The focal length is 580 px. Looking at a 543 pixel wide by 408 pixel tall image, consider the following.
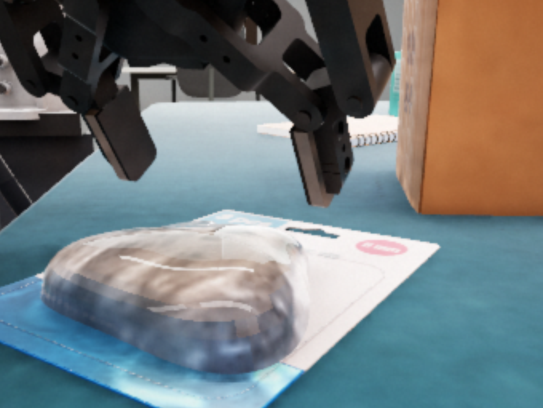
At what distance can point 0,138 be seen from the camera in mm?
686

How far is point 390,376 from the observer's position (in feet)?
0.53

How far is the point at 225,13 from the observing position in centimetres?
17.5

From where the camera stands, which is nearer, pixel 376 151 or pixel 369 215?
pixel 369 215

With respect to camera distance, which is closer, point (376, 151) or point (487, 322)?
point (487, 322)

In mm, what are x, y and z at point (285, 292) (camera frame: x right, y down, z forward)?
(4, 27, 177)

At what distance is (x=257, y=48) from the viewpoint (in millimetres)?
178

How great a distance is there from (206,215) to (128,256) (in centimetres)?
14.3

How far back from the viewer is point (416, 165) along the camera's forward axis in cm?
33.7

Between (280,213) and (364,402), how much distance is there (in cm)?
19.0

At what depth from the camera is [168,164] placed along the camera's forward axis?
19.25 inches

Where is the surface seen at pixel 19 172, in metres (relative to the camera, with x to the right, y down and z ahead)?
(-0.297, -0.038, 0.698)

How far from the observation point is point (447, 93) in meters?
0.31

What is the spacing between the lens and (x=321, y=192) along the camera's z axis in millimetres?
212

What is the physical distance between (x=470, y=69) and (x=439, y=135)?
0.04 metres

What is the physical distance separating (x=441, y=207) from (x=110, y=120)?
186 millimetres

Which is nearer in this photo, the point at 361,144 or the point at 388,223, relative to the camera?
the point at 388,223
